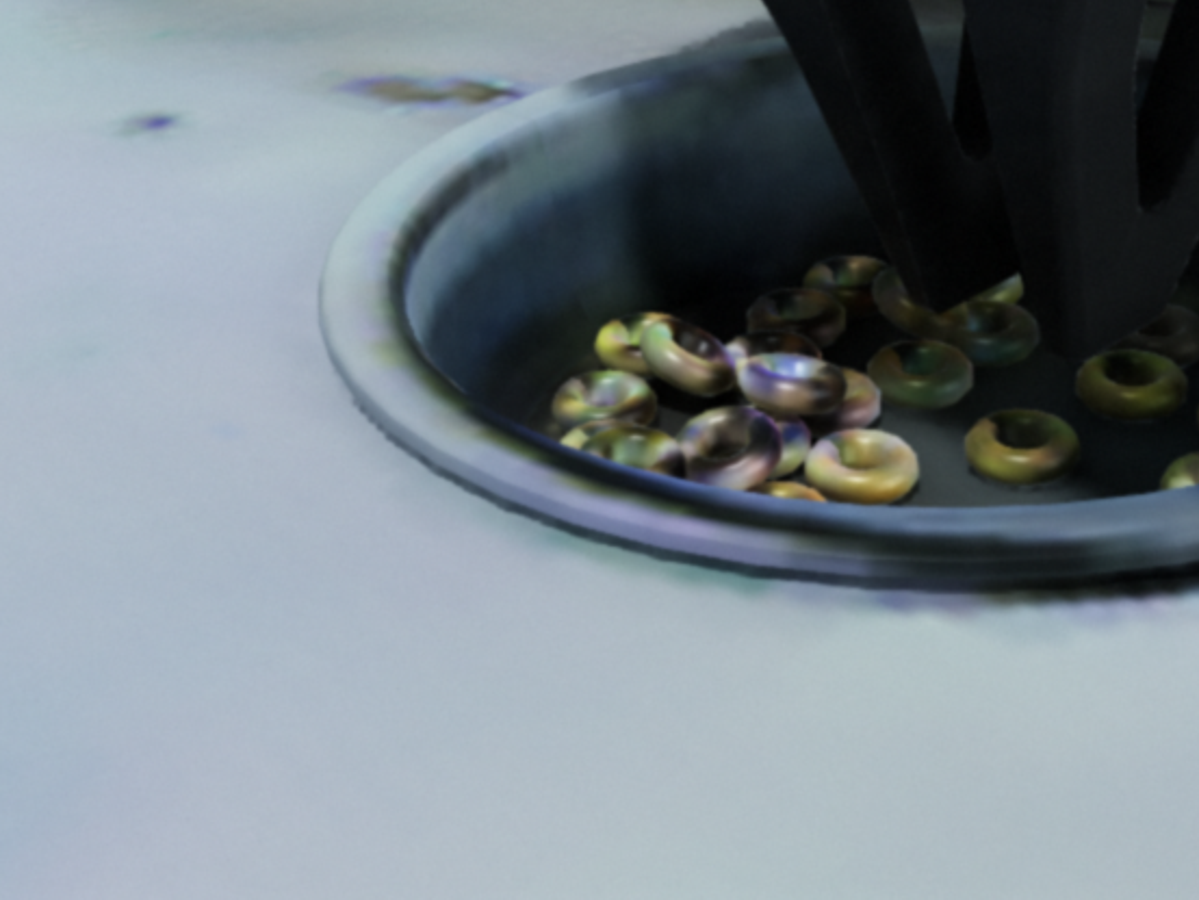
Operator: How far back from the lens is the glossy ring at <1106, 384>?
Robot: 21.5 cm
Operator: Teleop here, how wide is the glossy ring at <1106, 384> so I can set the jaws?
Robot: 1.1 cm
